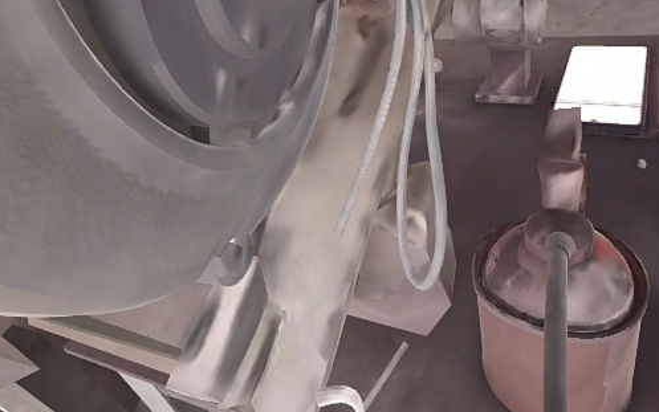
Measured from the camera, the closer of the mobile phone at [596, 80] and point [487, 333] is point [487, 333].
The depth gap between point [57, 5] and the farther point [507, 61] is 39.0 centimeters.
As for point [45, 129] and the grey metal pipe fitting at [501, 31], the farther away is the grey metal pipe fitting at [501, 31].
